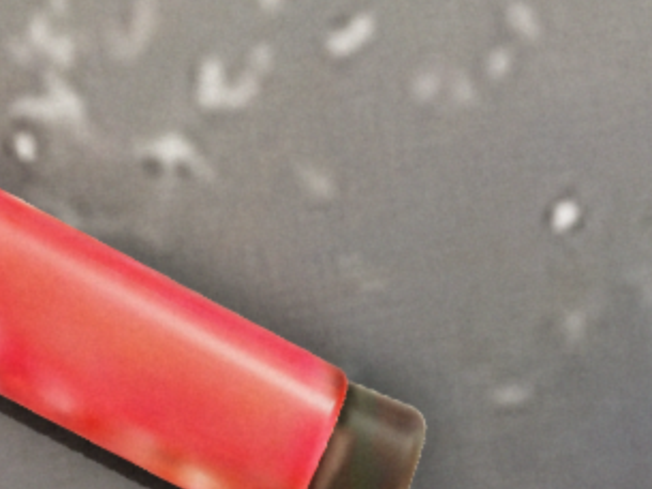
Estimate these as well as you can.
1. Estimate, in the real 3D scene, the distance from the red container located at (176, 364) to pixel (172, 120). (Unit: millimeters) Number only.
32
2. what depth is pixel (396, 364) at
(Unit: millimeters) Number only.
246
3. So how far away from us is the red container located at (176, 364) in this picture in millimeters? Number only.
231
